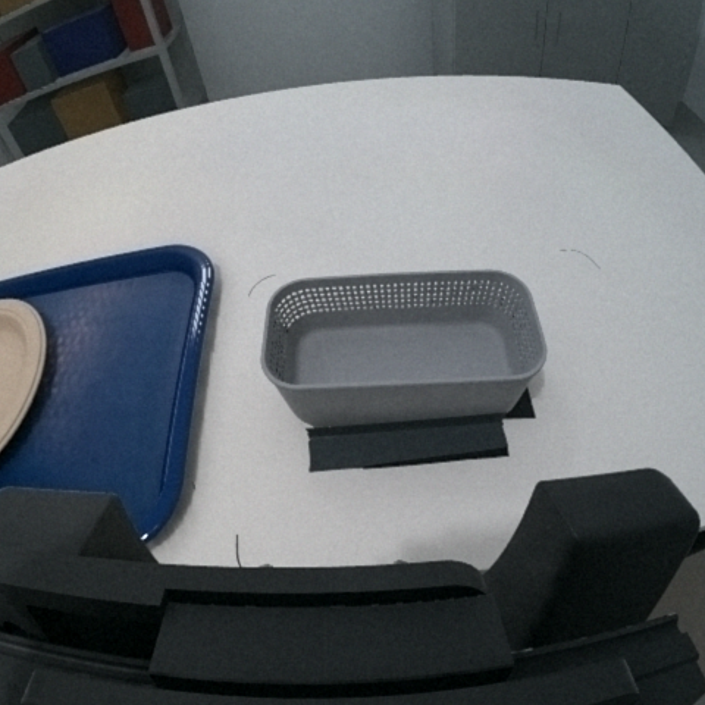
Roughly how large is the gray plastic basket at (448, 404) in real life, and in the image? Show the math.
True size: about 18.9 cm
Opposite edges: (267, 377), (546, 361)
Apparent size = sqrt((546 - 267)^2 + (377 - 361)^2) = 279 px
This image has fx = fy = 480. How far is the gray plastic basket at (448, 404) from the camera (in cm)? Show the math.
Distance from the camera = focal length * true size / apparent size = 480 * 18.9 / 279 = 32.5 cm
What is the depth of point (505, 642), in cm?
3.2
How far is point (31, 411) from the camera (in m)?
0.387
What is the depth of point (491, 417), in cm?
31.7
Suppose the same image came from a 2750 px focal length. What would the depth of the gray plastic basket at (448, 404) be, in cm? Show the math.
Distance from the camera = focal length * true size / apparent size = 2750 * 18.9 / 279 = 186.3 cm
